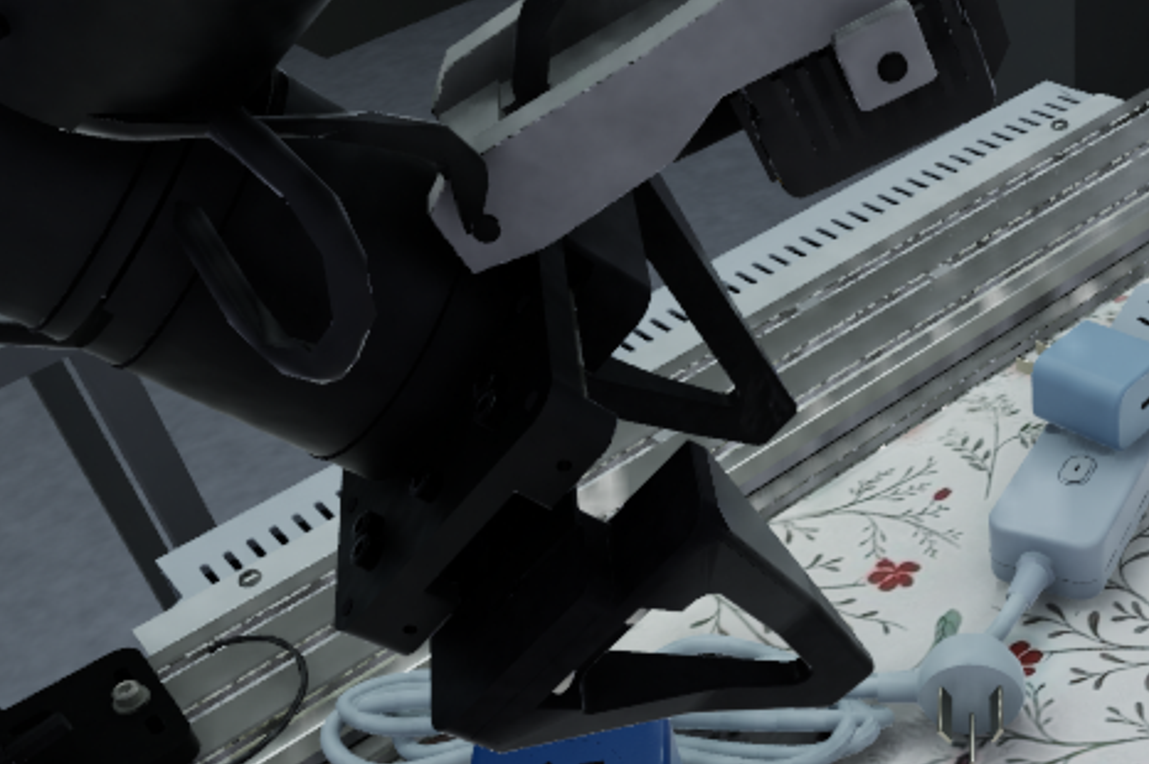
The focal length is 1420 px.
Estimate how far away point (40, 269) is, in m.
0.210
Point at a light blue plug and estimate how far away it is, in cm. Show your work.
Position in the image: (1068, 383)
Opposite edges: (1073, 433), (1114, 330)
Size in the image = √((1114 - 1073)² + (433 - 330)²) = 111 px
Actual size ≈ 4.2 cm
Distance from the camera = focal length · actual size / size in the image = 1420 · 4.2 / 111 = 53.7 cm
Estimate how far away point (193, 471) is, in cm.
201.6
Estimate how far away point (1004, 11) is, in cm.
151.3
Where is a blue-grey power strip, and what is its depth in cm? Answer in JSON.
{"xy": [1068, 555], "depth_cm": 49.2}
